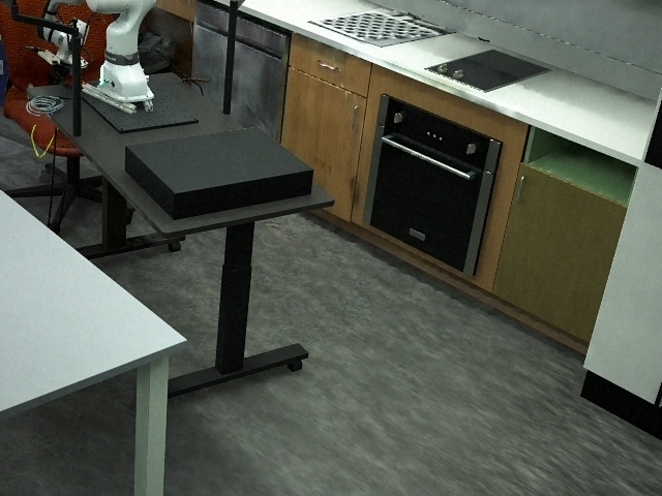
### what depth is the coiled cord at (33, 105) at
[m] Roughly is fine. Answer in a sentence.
The coiled cord at (33, 105) appears at a camera distance of 3.6 metres.

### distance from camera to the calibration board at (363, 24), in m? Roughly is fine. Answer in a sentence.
From the viewpoint of this photo, the calibration board at (363, 24) is 4.5 metres away.

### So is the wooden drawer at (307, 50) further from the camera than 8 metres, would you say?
No.

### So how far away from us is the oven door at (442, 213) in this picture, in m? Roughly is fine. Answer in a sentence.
Judging by eye, the oven door at (442, 213) is 4.2 metres from the camera.

